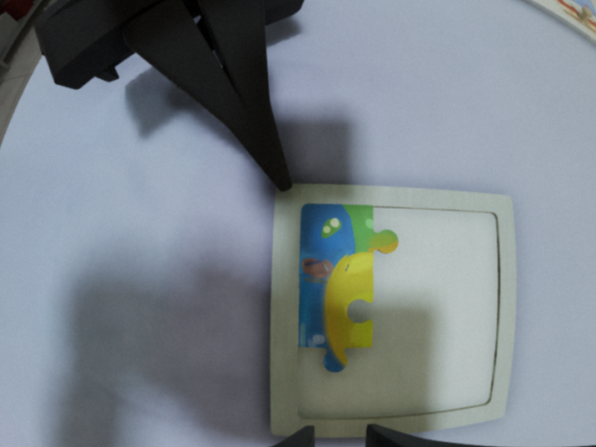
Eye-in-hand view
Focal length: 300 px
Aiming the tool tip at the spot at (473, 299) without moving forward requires 6.0 cm to the right and 4.2 cm up.
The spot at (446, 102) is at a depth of 13.1 cm.
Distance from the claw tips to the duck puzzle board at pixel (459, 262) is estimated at 8.5 cm.
